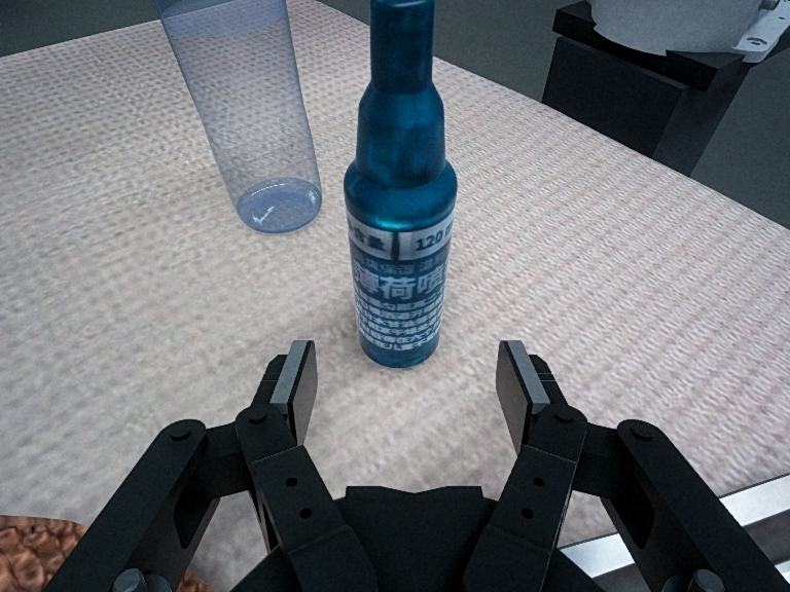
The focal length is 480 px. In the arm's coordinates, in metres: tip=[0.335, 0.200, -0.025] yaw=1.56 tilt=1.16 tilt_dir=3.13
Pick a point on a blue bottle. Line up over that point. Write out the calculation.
Blue bottle: pixel (404, 258)
Where the gripper would land: (404, 422)
Gap right in the picture ≈ -0.001 m
Gap up in the picture ≈ 0.027 m
Picture right, in the arm's axes = (cos(yaw), sin(yaw)) = (cos(1.56), sin(1.56)) = (0.011, 1.000)
Picture up, in the arm's axes = (-sin(yaw), cos(yaw)) = (-1.000, 0.011)
Move = gap right × picture right + gap up × picture up = -0.001 × (0.011, 1.000) + 0.027 × (-1.000, 0.011) = (-0.027, -0.001) m
Goal = tip + move = (0.335, 0.200) + (-0.027, -0.001) = (0.308, 0.199) m
Length of the move = √((-0.027)² + (-0.001)²) = 0.027 m
Lined up to begin with (within 0.02 m)? 0.027 ≥ 0.02, so no
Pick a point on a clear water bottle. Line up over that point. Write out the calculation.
Clear water bottle: pixel (255, 76)
Where the gripper would land: (404, 422)
Gap right in the picture ≈ -0.066 m
Gap up in the picture ≈ 0.119 m
Picture right, in the arm's axes = (cos(yaw), sin(yaw)) = (cos(1.56), sin(1.56)) = (0.011, 1.000)
Picture up, in the arm's axes = (-sin(yaw), cos(yaw)) = (-1.000, 0.011)
Move = gap right × picture right + gap up × picture up = -0.066 × (0.011, 1.000) + 0.119 × (-1.000, 0.011) = (-0.120, -0.065) m
Goal = tip + move = (0.335, 0.200) + (-0.120, -0.065) = (0.215, 0.135) m
Length of the move = √((-0.120)² + (-0.065)²) = 0.136 m
Lined up to begin with (within 0.02 m)? 0.136 ≥ 0.02, so no
